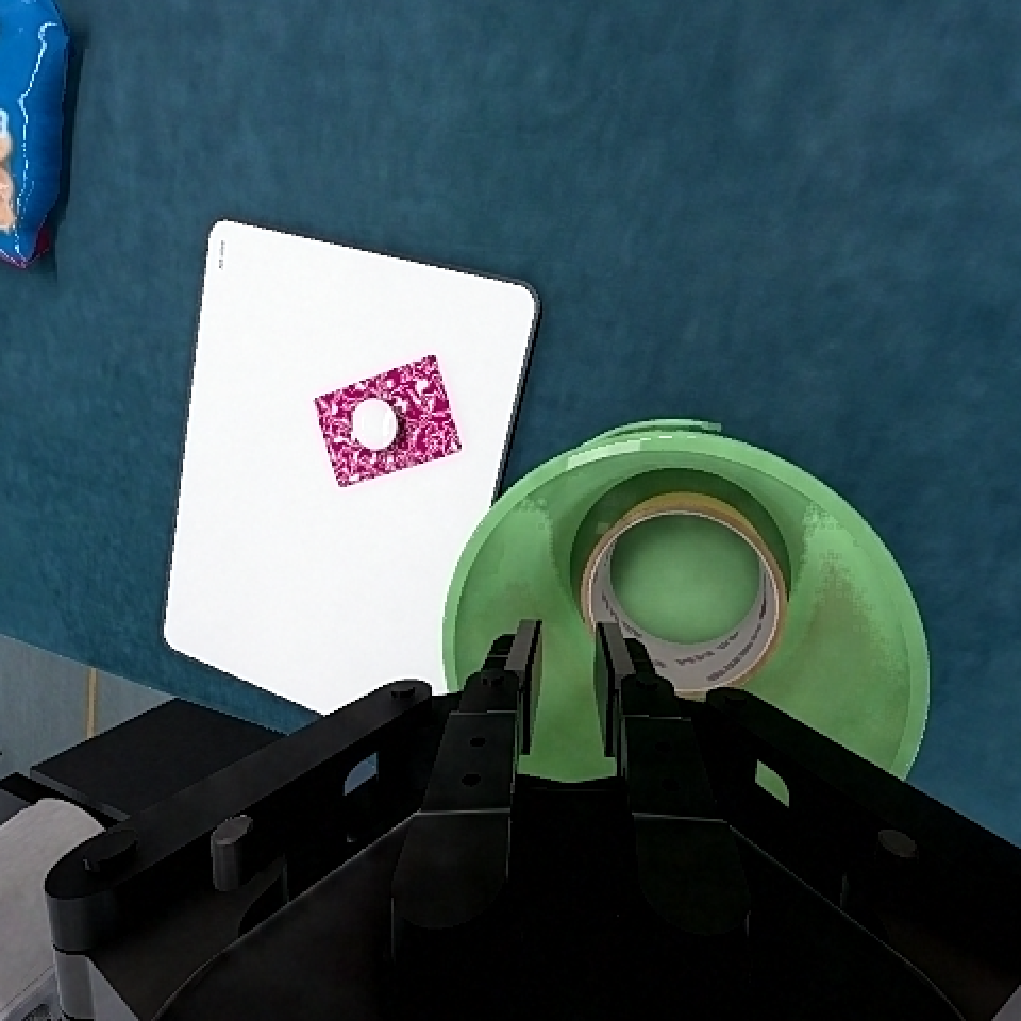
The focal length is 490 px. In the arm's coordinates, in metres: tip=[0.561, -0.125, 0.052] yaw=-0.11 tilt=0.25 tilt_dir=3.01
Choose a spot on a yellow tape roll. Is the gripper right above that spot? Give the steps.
Yellow tape roll: at (756, 628)
Spot straight below the gripper: (624, 566)
Offset right in the image ≈ 0.066 m
Offset up in the image ≈ -0.017 m
Image right, in the arm's axes = (cos(yaw), sin(yaw)) = (cos(-0.11), sin(-0.11)) = (0.994, -0.110)
Image up, in the arm's axes = (-sin(yaw), cos(yaw)) = (0.110, 0.994)
Move = offset right · image right + offset up · image up = 0.066 · (0.994, -0.110) + (-0.017) · (0.110, 0.994) = (0.064, -0.024) m
Goal = tip + move = (0.561, -0.125) + (0.064, -0.024) = (0.625, -0.149) m
Length of the move = √(0.064² + (-0.024)²) = 0.068 m
Lined up (within 0.02 m)? 0.068 ≥ 0.02, so no
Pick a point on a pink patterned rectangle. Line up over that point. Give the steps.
Pink patterned rectangle: at (422, 392)
Spot straight below the gripper: (624, 566)
Offset right in the image ≈ -0.119 m
Offset up in the image ≈ 0.091 m
Image right, in the arm's axes = (cos(yaw), sin(yaw)) = (cos(-0.11), sin(-0.11)) = (0.994, -0.110)
Image up, in the arm's axes = (-sin(yaw), cos(yaw)) = (0.110, 0.994)
Move = offset right · image right + offset up · image up = -0.119 · (0.994, -0.110) + 0.091 · (0.110, 0.994) = (-0.108, 0.104) m
Goal = tip + move = (0.561, -0.125) + (-0.108, 0.104) = (0.453, -0.021) m
Length of the move = √((-0.108)² + 0.104²) = 0.150 m
Lined up already (within 0.02 m)? 0.150 ≥ 0.02, so no
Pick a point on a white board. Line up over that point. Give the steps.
White board: at (283, 564)
Spot straight below the gripper: (624, 566)
Offset right in the image ≈ -0.221 m
Offset up in the image ≈ -0.018 m
Image right, in the arm's axes = (cos(yaw), sin(yaw)) = (cos(-0.11), sin(-0.11)) = (0.994, -0.110)
Image up, in the arm's axes = (-sin(yaw), cos(yaw)) = (0.110, 0.994)
Move = offset right · image right + offset up · image up = -0.221 · (0.994, -0.110) + (-0.018) · (0.110, 0.994) = (-0.222, 0.006) m
Goal = tip + move = (0.561, -0.125) + (-0.222, 0.006) = (0.339, -0.119) m
Length of the move = √((-0.222)² + 0.006²) = 0.222 m
Lined up already (within 0.02 m)? 0.222 ≥ 0.02, so no
